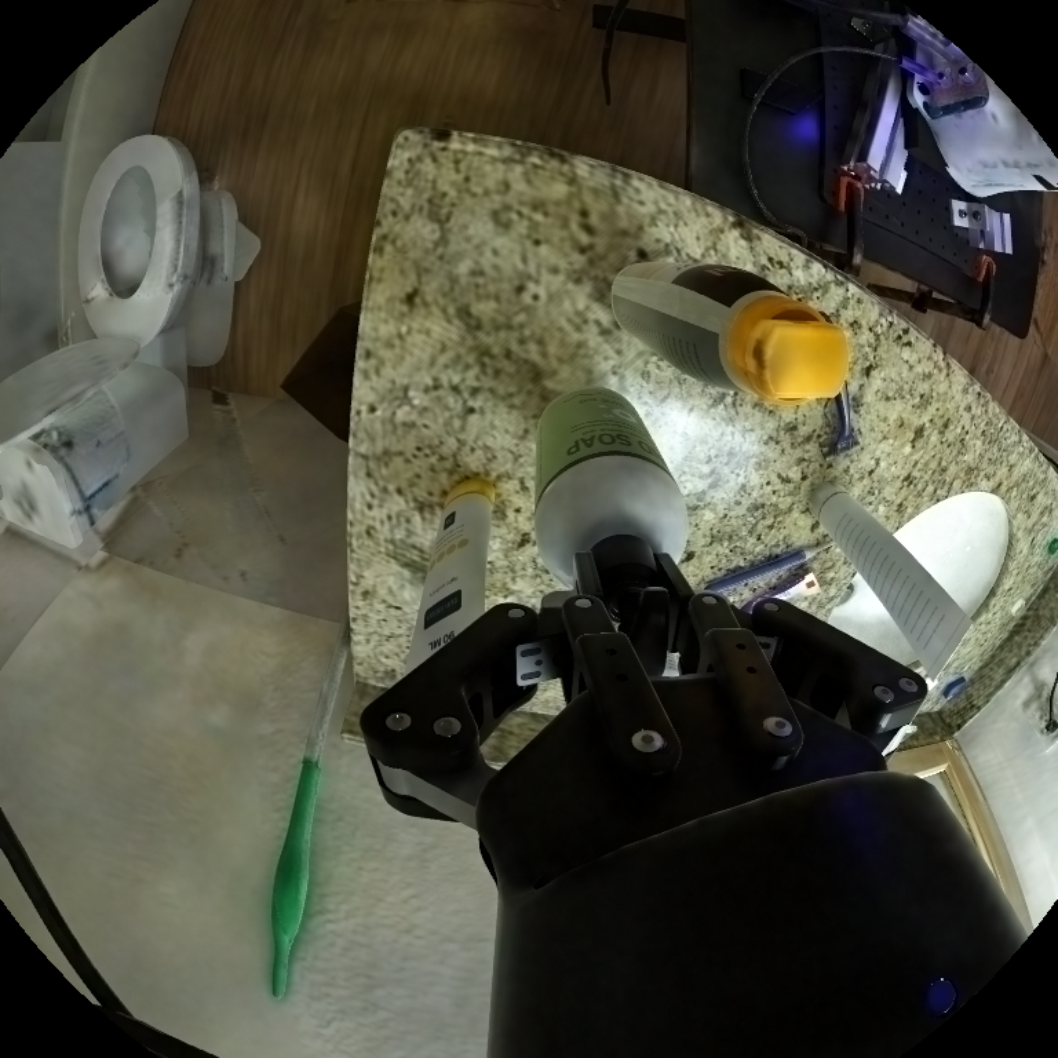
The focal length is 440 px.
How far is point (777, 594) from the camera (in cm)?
40.2
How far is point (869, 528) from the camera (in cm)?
27.1
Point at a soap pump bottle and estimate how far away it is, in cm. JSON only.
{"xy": [615, 467], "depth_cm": 16.6}
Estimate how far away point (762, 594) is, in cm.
40.5
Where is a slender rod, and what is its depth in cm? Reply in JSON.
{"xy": [294, 876], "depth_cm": 26.8}
